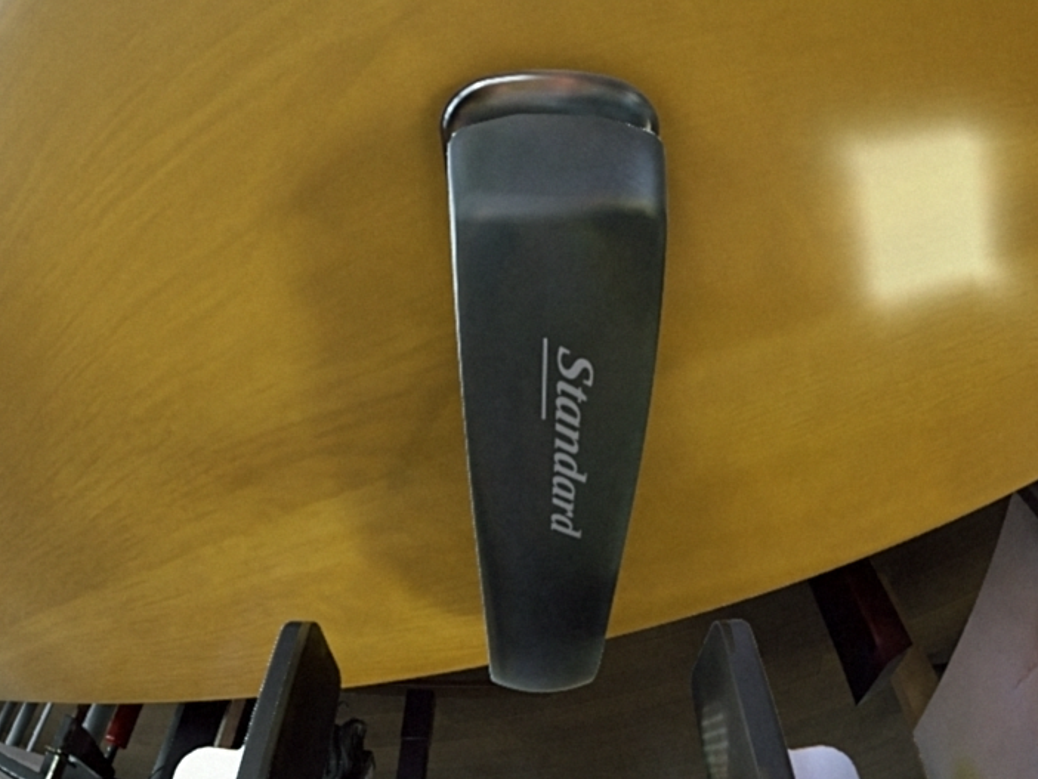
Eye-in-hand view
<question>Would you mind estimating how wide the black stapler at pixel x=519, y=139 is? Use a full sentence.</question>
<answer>The black stapler at pixel x=519, y=139 has a width of 2.8 cm.</answer>
